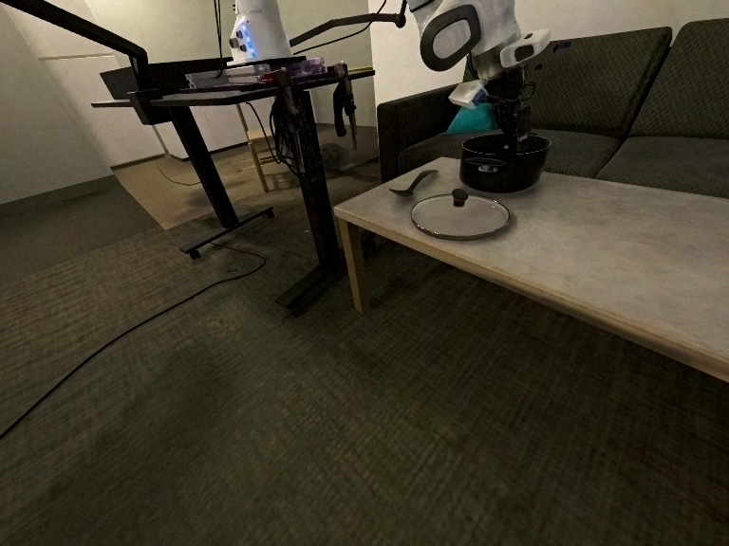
How far back from the lens is the clear glass pot lid at x=464, y=219, in centimeters? Answer: 61.2 cm
The clear glass pot lid at x=464, y=219 to the black pot at x=498, y=173, how far, in centimeters? Answer: 21.6 cm
What's the distance from my viewpoint to the black pot at x=498, y=173, in centimeters? Answer: 71.5 cm
